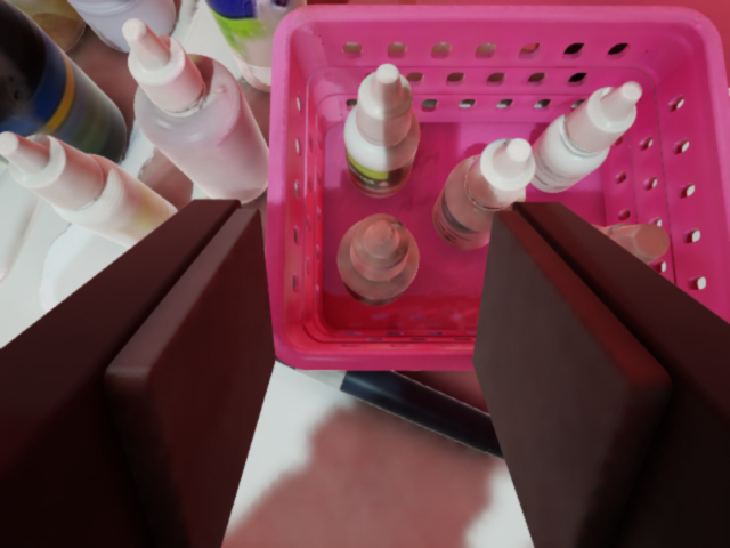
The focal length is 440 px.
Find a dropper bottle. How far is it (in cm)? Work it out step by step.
Pixel: (392, 171)
Edges: (345, 148), (415, 155)
Span in pixels = sqrt((415 - 345)^2 + (155 - 148)^2) = 70 px
Actual span ≈ 2.6 cm
Depth = focal length * actual span / span in pixels = 440 * 2.6 / 70 = 16.3 cm
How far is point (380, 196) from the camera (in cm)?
19.8
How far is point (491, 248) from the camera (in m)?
0.063
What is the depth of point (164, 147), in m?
0.146
